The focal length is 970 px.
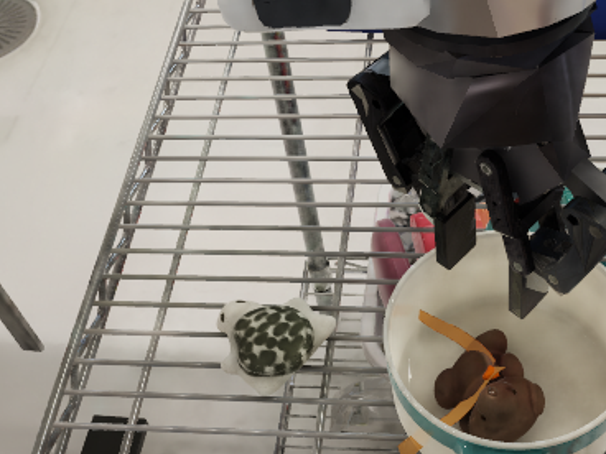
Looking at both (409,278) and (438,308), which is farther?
(438,308)

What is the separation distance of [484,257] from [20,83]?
4.928ft

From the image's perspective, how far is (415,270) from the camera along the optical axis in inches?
19.81

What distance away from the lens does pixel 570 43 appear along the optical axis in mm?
317

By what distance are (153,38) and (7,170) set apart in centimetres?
39.3

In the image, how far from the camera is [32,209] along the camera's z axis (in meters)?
1.641

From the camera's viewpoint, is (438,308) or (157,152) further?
(157,152)

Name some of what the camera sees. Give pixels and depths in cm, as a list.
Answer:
- brown toy (486,387): 48.5 cm

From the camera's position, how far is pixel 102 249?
61.6 cm

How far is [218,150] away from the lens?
1.675 meters

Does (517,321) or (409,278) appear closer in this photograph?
(409,278)

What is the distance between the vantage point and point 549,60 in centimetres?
31.3

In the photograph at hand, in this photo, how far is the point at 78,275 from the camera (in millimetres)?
1538

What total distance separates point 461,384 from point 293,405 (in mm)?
860

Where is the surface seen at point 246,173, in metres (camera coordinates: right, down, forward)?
(-0.095, -0.090, 1.632)

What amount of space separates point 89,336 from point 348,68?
4.092 ft

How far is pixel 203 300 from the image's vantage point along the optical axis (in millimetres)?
1476

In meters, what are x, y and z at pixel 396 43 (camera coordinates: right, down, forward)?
(0.032, -0.063, 0.330)
